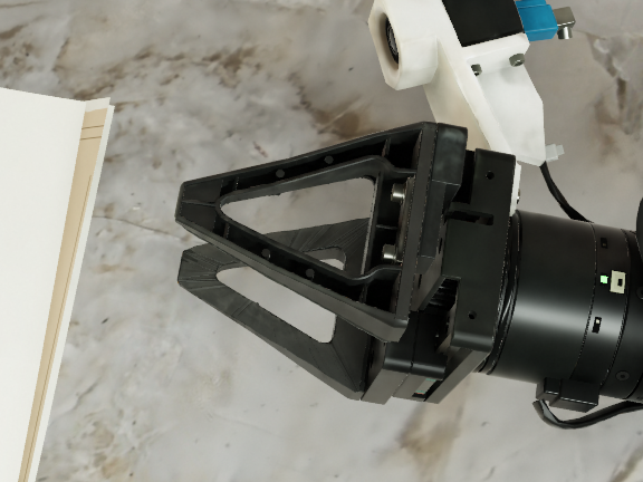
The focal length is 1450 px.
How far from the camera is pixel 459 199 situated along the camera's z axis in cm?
45.5

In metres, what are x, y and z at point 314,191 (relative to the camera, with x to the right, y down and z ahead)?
(-0.003, -0.023, 0.662)

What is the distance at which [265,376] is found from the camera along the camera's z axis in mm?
637

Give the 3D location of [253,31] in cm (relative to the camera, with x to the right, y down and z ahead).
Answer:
(-3.2, -9.8, 68.0)

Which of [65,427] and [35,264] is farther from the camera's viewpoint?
[65,427]

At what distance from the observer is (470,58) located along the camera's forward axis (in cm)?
49.2

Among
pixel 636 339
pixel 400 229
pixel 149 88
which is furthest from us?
pixel 149 88

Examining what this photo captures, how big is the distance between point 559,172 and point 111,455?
24.2 cm

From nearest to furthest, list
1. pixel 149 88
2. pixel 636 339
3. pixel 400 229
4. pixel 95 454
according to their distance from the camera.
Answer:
1. pixel 400 229
2. pixel 636 339
3. pixel 95 454
4. pixel 149 88

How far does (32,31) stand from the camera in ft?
2.197

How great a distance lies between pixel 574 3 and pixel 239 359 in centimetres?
23.8

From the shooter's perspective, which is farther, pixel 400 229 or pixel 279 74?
pixel 279 74

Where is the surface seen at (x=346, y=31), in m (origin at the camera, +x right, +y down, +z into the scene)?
(0.012, -0.099, 0.685)

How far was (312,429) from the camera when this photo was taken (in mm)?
633

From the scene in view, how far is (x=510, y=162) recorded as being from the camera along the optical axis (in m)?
0.449

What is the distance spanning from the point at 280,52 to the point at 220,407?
169 millimetres

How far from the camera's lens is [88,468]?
62.0cm

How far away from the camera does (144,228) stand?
65.0 cm

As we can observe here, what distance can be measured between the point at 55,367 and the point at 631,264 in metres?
0.188

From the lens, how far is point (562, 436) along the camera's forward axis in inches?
25.32

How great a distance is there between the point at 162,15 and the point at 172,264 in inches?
4.73

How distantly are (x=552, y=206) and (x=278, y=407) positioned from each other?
158mm

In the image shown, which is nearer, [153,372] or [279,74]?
[153,372]
